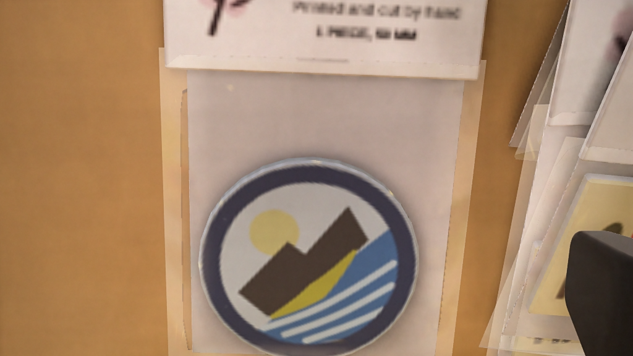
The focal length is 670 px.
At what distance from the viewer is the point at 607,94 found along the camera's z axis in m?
0.11

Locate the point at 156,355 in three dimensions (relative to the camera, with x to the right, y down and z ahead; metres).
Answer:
(-0.036, 0.040, 0.151)

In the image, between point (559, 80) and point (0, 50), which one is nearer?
point (559, 80)

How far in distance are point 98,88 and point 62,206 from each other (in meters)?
0.03

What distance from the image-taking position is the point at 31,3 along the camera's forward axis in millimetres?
127

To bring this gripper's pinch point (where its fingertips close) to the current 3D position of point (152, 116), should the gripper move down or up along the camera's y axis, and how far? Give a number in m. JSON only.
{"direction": "up", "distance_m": 0.025}

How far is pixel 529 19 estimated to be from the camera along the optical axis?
5.10 inches

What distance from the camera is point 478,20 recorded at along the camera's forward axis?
128 millimetres

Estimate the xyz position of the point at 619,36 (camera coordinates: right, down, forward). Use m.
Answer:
(0.047, -0.022, 0.104)

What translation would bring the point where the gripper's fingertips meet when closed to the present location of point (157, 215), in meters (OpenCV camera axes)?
(-0.028, -0.005, 0.051)

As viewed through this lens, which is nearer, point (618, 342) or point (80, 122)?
point (618, 342)

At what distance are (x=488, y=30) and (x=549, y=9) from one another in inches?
0.48

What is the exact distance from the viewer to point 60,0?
0.418 feet

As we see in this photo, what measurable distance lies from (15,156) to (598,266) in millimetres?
111

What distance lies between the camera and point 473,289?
14.7 centimetres

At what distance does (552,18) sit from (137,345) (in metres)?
0.11

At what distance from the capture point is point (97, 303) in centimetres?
14.7

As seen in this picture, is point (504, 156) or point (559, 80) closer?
point (559, 80)

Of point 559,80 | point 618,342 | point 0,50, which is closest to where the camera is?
point 618,342

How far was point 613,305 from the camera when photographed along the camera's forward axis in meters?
0.07

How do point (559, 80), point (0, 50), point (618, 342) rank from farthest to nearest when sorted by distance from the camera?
1. point (0, 50)
2. point (559, 80)
3. point (618, 342)

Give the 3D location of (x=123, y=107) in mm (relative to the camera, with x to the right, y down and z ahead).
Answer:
(-38, -14, 134)

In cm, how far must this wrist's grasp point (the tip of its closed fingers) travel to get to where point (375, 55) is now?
5.6

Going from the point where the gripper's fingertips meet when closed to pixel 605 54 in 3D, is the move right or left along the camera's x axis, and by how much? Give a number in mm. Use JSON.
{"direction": "right", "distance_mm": 51}

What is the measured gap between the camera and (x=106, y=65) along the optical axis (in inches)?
5.17

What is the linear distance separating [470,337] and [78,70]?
101 mm
